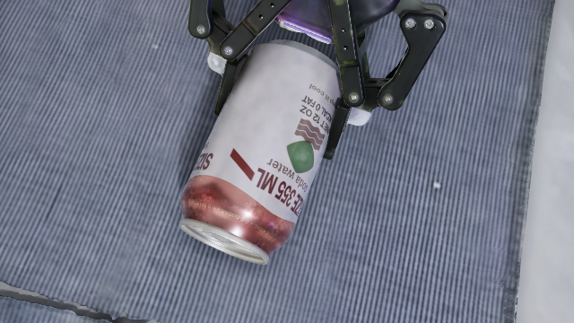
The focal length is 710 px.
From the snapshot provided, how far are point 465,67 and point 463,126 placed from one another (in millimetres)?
47

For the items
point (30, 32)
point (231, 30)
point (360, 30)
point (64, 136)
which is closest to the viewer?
point (360, 30)

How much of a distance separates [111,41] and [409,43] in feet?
0.734

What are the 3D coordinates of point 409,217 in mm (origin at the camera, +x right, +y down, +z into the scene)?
(78, 36, 452)

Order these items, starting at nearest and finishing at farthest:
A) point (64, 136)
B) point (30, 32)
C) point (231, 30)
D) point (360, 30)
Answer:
1. point (360, 30)
2. point (231, 30)
3. point (64, 136)
4. point (30, 32)

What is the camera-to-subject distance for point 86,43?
0.494 m

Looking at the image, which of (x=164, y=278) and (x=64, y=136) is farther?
(x=64, y=136)

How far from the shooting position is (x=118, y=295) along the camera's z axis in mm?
422

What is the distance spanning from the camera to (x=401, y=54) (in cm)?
50.2

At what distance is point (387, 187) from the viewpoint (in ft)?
1.507

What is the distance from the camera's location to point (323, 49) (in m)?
0.501

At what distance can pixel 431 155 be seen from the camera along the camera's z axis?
1.543 ft

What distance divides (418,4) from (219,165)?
136mm

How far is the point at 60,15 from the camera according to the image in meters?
0.502

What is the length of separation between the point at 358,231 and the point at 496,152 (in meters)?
0.110

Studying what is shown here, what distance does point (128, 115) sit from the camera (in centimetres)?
47.2

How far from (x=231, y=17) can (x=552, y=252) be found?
10.58 inches

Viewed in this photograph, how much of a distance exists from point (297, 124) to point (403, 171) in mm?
105

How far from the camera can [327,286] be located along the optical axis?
431mm

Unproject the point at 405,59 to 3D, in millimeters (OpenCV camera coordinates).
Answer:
(63, -54, 378)

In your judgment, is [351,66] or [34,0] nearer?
[351,66]

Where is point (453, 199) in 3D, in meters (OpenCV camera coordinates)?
(0.107, 0.025, 0.458)
